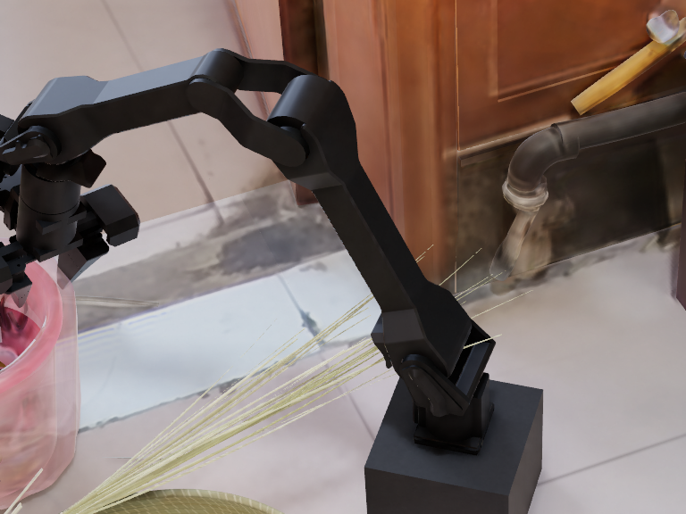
1. Relative to the spot at pixel x=189, y=449, how far back does the straw scraps seen at x=79, y=298 sit? [m] Roughly is fine. Leave out the unit.
0.4
2. How far off is the straw scraps seen at x=79, y=298 from the spot at pixel x=92, y=247? [m] Roughly is fine. Leave out the unit.
0.3
3. Compute the depth of the spot at pixel x=173, y=506 in camera coordinates. [m] Roughly is fine. Leave out the unit.
2.0
